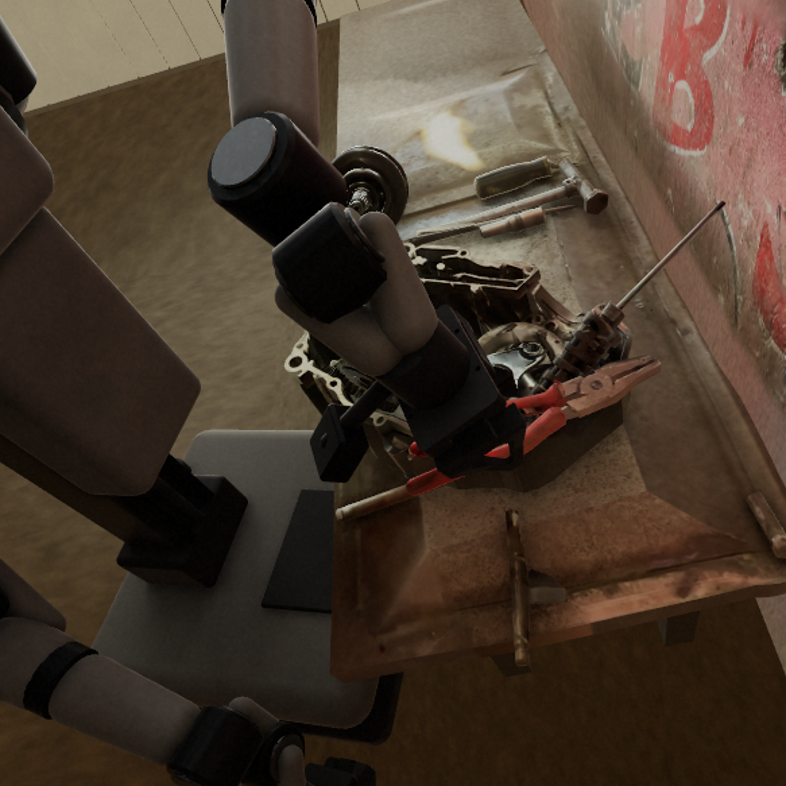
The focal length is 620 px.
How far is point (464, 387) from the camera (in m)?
0.414
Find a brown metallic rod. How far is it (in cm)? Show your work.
Pixel: (533, 585)
Edge pixels: (511, 588), (560, 585)
Size in pixels = √((560 − 511)² + (588 − 585)²) = 49 px
Actual size ≈ 4.1 cm
Depth = focal length × actual size / size in pixels = 620 × 4.1 / 49 = 51.9 cm
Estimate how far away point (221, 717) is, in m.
0.547
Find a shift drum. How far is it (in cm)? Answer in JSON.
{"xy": [596, 336], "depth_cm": 52.7}
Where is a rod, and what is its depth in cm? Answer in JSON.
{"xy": [379, 504], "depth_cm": 62.2}
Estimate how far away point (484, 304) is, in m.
0.646
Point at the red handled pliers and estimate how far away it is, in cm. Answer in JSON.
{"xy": [556, 398], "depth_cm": 51.5}
